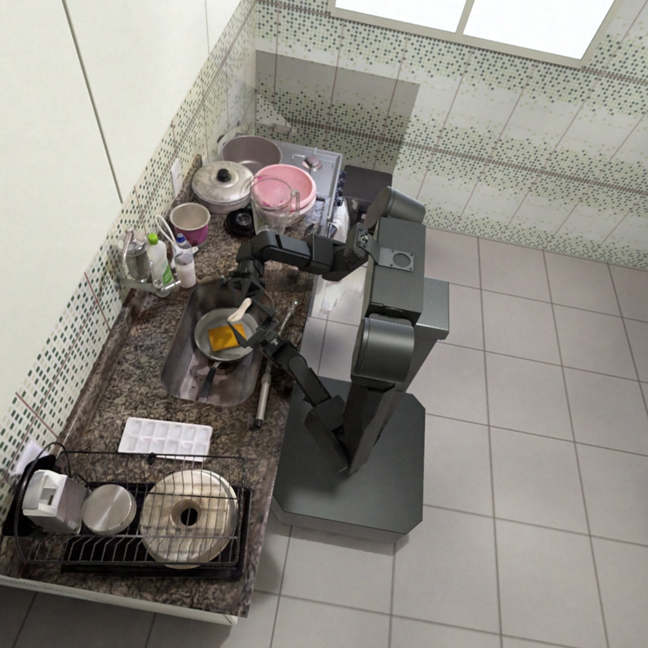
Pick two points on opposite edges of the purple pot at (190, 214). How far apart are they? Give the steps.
Actual size ≈ 11.5 cm
Edges: (171, 222), (208, 225)
Apparent size = √((208 − 171)² + (225 − 222)²) = 37 px
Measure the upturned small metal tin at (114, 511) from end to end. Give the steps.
Actual size ≈ 9.7 cm
Edges: (85, 503), (134, 517)
Apparent size = √((134 − 85)² + (517 − 503)²) = 51 px
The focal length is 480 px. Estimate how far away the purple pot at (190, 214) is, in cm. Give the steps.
Distance from the camera = focal length × actual size ÷ apparent size = 480 × 11.5 ÷ 37 = 149.2 cm
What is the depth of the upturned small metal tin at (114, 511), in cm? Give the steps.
Distance from the camera = focal length × actual size ÷ apparent size = 480 × 9.7 ÷ 51 = 91.3 cm
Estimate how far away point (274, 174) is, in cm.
176.2
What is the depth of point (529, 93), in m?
2.379
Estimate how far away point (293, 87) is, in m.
2.528
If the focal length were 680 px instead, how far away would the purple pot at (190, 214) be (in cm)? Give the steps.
Distance from the camera = focal length × actual size ÷ apparent size = 680 × 11.5 ÷ 37 = 211.4 cm
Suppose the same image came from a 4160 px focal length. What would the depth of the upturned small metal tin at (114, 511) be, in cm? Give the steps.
Distance from the camera = focal length × actual size ÷ apparent size = 4160 × 9.7 ÷ 51 = 791.2 cm
